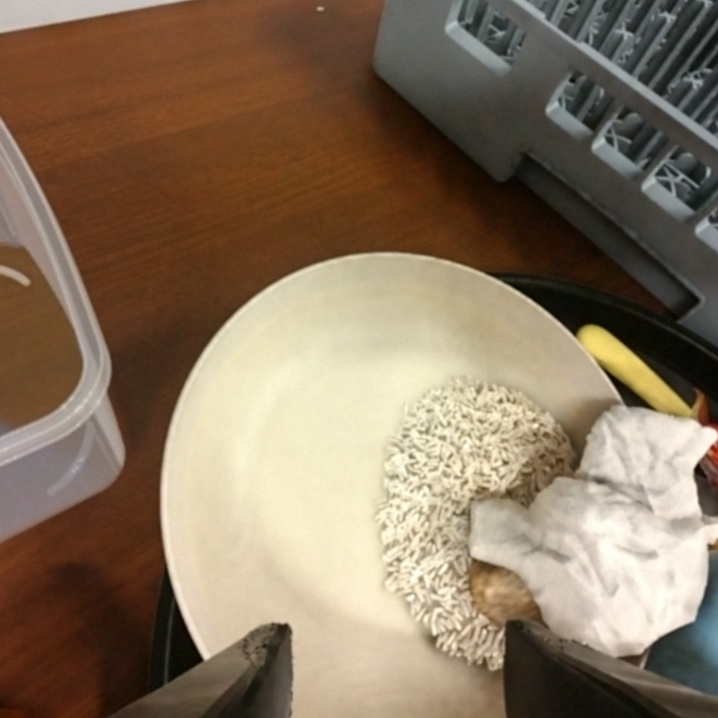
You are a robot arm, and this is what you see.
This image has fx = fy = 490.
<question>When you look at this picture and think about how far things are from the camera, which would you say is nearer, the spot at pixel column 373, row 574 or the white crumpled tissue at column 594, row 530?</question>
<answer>The white crumpled tissue at column 594, row 530.</answer>
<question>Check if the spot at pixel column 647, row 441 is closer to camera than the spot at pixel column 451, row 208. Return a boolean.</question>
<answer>True</answer>
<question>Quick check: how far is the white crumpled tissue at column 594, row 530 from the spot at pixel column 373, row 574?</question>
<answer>~0.091 m.</answer>
